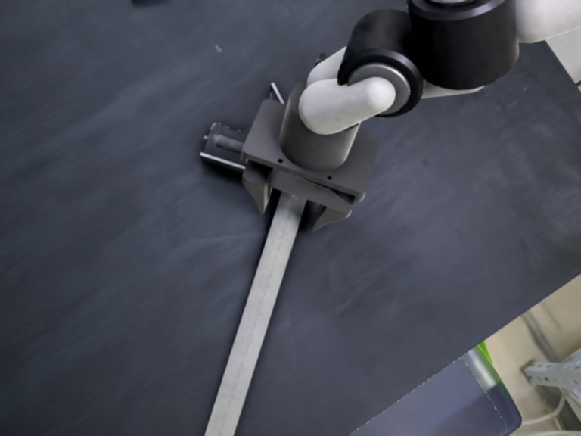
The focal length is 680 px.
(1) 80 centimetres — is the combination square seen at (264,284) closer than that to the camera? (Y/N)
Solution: Y
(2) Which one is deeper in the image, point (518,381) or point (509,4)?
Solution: point (518,381)
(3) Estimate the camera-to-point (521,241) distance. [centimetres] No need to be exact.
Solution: 65
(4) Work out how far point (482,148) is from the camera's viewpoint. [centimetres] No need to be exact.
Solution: 67
